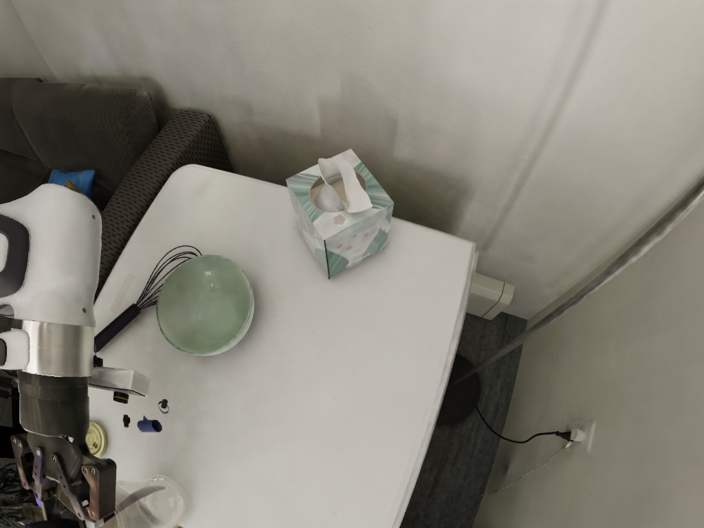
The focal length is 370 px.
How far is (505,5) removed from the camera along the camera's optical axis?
0.40m

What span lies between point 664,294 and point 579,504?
440 millimetres

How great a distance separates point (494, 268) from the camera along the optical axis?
1.03m

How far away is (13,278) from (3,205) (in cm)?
8.0

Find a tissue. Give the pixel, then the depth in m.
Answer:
(346, 172), 0.436 m

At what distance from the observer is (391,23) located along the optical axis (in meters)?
0.49

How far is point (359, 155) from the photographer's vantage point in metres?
0.81

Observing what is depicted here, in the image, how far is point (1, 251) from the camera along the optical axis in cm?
20.7

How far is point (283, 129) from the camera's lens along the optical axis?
820 mm

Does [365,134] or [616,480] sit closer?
[616,480]

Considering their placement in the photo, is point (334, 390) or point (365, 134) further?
point (365, 134)

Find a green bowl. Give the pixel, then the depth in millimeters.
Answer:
(207,300), 554 millimeters

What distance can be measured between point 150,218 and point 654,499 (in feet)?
3.29

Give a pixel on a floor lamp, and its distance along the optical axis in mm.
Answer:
[463, 383], 1125 mm

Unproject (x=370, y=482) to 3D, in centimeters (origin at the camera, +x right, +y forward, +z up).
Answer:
(2.6, 44.4, -30.3)

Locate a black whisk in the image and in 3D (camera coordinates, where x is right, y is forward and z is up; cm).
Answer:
(108, 335), at (-40.5, 50.7, -11.9)

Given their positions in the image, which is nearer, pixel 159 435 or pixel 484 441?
pixel 159 435

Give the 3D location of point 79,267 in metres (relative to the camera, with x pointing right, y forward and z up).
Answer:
(-0.243, 0.264, -0.003)

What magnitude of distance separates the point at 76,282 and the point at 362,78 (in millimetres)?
569

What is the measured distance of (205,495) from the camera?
0.43 meters

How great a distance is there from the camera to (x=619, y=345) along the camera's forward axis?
2.028 ft
